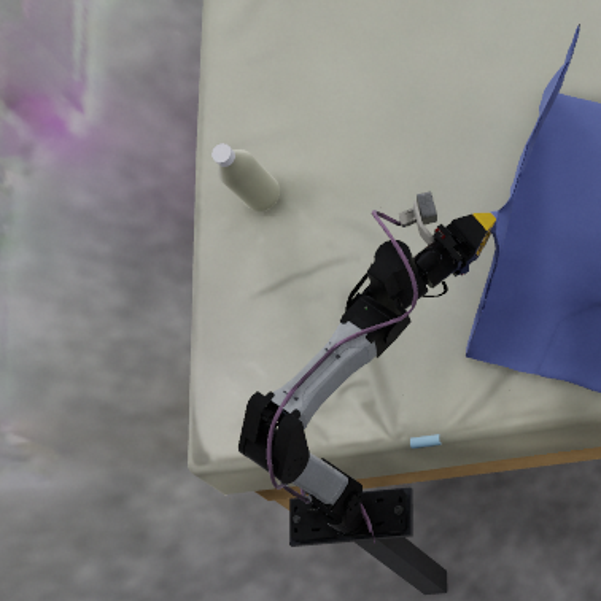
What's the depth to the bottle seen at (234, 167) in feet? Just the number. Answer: 14.9
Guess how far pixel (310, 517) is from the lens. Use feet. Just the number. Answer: 14.6
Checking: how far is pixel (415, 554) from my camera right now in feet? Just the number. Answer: 15.4
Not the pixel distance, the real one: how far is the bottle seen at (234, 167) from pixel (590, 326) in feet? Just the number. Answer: 2.2
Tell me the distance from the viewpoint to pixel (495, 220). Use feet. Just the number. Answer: 13.7
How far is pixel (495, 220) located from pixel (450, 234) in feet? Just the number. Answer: 0.3
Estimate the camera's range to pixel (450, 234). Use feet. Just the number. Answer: 13.6
